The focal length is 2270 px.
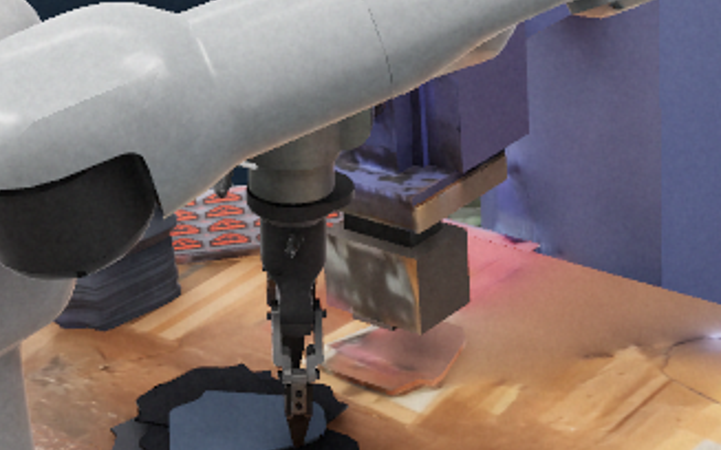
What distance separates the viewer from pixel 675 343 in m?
1.857

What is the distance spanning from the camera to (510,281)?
6.479ft

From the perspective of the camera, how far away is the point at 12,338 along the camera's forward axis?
53.48 inches

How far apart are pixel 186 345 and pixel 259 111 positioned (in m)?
0.700

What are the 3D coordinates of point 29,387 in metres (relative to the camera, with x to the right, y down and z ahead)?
(-0.272, 0.133, 1.858)

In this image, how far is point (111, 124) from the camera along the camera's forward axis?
3.911 feet

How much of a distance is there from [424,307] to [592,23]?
0.308 metres

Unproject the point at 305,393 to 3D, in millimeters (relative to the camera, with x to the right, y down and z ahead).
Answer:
(-41, 124, 1671)

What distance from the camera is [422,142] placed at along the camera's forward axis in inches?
69.03

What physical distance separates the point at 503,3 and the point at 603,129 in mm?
719

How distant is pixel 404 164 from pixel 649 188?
285 mm

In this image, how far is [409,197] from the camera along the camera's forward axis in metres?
1.718

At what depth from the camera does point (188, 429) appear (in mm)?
1744

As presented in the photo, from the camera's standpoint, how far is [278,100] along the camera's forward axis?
4.047 feet

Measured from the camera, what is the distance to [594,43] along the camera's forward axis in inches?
75.96

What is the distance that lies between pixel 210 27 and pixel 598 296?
2.550 ft

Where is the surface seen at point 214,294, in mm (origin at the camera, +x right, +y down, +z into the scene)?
(-127, 61, 1988)

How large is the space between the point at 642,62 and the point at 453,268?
0.255m
